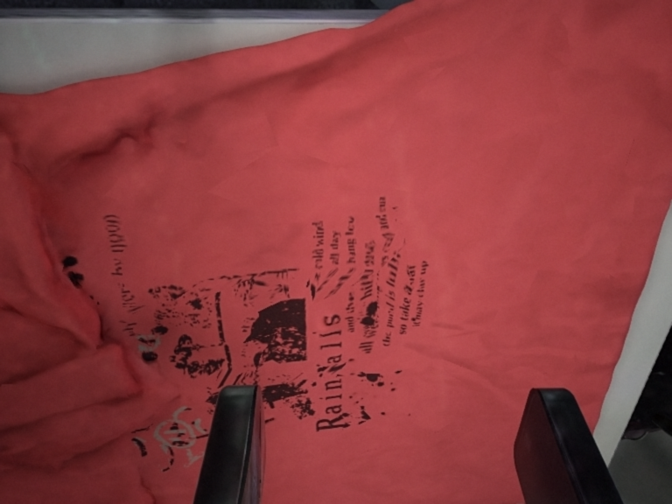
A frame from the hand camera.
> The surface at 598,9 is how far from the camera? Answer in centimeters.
The surface at 598,9 has a depth from the camera of 25.3 centimeters.
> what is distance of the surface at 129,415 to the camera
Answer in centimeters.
The distance from the camera to the surface at 129,415 is 34.0 centimeters.
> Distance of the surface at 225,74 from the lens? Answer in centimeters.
The camera sees the surface at 225,74 at a depth of 24.2 centimeters.
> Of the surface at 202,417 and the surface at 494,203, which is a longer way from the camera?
Between the surface at 202,417 and the surface at 494,203, the more distant from the lens is the surface at 202,417.
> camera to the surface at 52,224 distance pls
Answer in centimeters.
From the look of it, the surface at 52,224 is 26.6 centimeters from the camera.
